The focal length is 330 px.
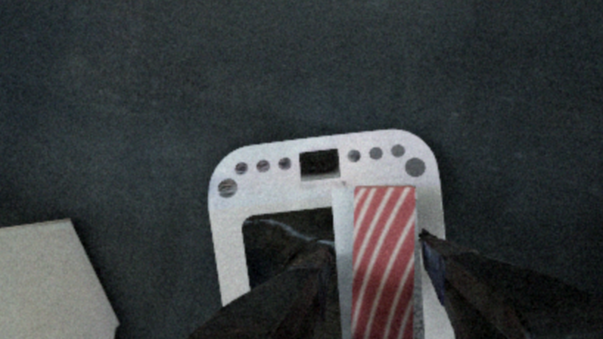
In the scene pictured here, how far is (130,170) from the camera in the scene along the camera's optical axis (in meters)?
0.28

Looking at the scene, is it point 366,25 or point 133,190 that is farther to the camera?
point 133,190

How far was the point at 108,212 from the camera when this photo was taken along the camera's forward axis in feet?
0.93

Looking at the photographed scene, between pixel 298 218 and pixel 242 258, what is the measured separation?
4.7 centimetres

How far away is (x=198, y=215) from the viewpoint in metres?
0.27

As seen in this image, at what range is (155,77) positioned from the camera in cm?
28.0

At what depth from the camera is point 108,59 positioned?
0.943 ft

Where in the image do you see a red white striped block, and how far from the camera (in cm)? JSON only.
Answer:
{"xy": [392, 330], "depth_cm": 12.1}

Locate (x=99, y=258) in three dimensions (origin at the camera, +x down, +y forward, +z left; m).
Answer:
(0.073, 0.285, 0.154)

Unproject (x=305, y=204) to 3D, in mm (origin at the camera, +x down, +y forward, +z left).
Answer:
(24, 220, -5)

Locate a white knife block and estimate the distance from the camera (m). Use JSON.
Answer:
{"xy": [37, 330], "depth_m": 0.222}

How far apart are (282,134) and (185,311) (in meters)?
0.16

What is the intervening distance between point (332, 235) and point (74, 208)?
208 millimetres

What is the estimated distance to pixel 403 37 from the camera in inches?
9.61

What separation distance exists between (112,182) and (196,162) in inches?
2.66

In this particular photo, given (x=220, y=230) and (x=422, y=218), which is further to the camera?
(x=220, y=230)

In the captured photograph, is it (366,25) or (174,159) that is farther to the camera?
(174,159)

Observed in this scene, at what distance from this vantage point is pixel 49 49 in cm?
29.6

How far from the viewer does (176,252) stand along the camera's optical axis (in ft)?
0.90
